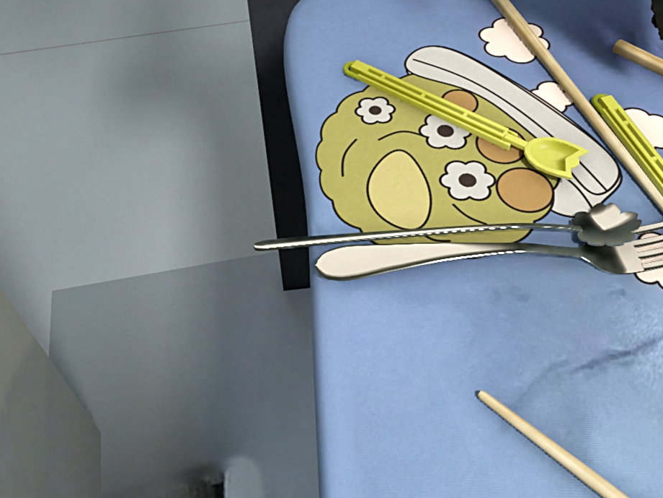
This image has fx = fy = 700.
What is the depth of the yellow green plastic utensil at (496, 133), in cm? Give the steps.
Physical size ~ 12.9 cm
Opposite edges: (358, 80), (577, 165)
Apparent size = sqrt((577 - 358)**2 + (165 - 80)**2) = 235 px
Depth = focal length * physical size / apparent size = 700 * 12.9 / 235 = 38.4 cm
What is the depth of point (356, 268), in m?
0.324
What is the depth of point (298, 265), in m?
0.865
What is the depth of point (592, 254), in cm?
32.7
